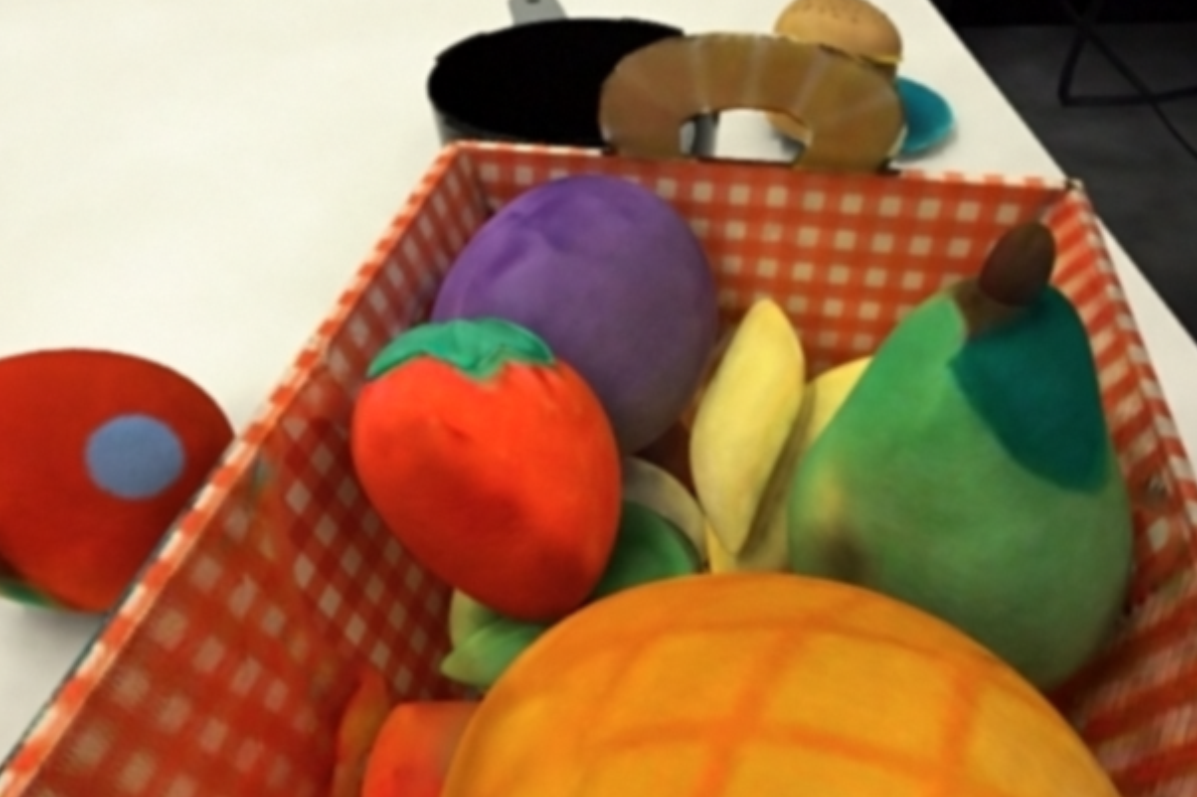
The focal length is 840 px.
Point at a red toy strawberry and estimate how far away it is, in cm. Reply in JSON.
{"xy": [513, 428], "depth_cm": 15.4}
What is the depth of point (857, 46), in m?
0.398
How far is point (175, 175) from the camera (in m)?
0.431
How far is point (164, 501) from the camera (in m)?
0.222
